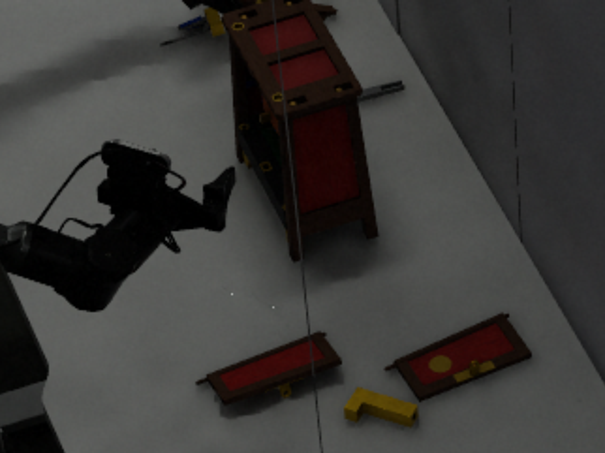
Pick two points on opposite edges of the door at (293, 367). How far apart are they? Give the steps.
True size: about 14.6 cm
Edge pixels: (219, 396), (336, 351)
Apparent size = sqrt((336 - 219)^2 + (396 - 351)^2) = 125 px
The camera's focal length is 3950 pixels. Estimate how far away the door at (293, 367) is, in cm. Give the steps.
Depth = focal length * true size / apparent size = 3950 * 14.6 / 125 = 461.4 cm
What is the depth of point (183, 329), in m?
4.590
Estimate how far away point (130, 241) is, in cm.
418.5
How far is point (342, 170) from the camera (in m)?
4.597
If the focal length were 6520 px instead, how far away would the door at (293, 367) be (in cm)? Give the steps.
Depth = focal length * true size / apparent size = 6520 * 14.6 / 125 = 761.5 cm
